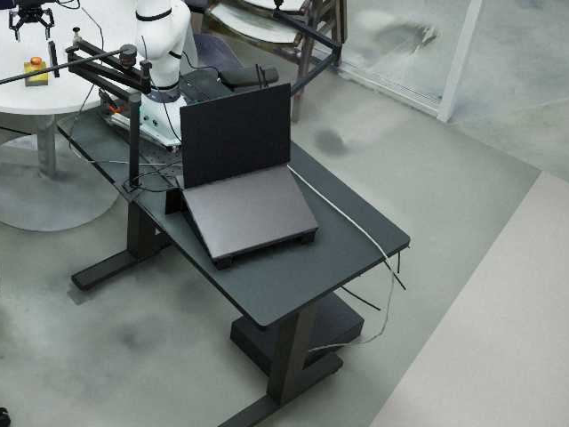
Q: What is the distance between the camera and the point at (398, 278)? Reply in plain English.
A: The point at (398, 278) sits about 3.77m away.
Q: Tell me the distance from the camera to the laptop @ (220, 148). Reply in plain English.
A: I'd say 2.70m.
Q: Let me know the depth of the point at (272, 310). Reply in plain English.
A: Roughly 2.57m from the viewpoint.
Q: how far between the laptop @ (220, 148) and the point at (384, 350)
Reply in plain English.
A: Straight line: 1.20m.
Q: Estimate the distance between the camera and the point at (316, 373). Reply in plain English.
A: It's 3.29m away.
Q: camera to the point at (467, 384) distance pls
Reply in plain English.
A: That's 3.44m.
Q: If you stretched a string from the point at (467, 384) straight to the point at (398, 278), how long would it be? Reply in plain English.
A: Around 0.54m.
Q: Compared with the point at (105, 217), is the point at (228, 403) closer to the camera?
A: Yes.
